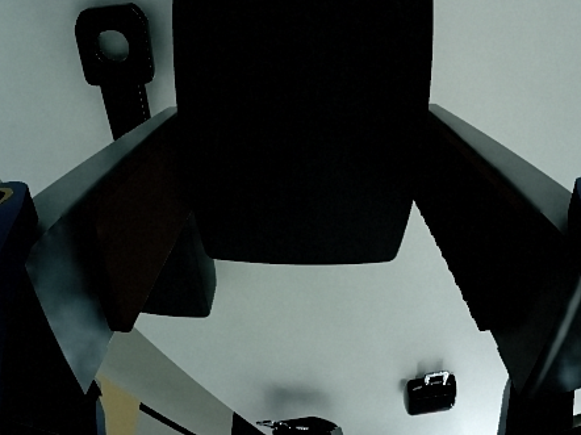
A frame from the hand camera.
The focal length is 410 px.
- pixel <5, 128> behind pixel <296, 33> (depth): 3.9 inches
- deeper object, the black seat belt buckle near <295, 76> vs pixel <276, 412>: Pixel <276, 412>
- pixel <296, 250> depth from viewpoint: 3.7 inches
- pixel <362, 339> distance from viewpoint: 11.7 inches
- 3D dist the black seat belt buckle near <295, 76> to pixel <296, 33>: 0.3 inches
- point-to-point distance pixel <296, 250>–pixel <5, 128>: 6.4 inches
